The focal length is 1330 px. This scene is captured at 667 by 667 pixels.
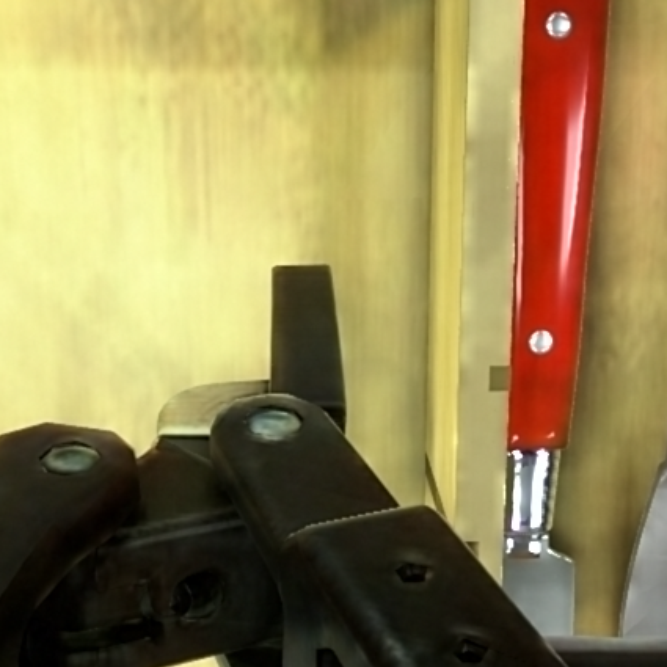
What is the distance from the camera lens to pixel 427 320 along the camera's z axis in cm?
22.3

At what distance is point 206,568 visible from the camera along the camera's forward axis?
0.397 feet

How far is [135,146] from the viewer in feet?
0.693

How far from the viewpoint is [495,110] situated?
0.178 meters

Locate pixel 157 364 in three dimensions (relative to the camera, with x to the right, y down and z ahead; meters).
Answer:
(-0.030, 0.005, 0.223)

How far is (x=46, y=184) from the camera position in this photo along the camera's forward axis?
0.212 m

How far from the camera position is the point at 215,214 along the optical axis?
21.5cm

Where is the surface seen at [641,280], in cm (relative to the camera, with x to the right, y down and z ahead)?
(5.1, -0.9, 22.3)

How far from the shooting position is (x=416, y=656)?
0.285ft

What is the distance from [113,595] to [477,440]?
0.276 feet

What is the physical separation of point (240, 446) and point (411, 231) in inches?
4.16

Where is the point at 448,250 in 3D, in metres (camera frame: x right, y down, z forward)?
(0.017, -0.012, 0.198)

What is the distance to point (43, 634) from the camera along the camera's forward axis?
0.401 feet

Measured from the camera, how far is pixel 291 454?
11.7 cm
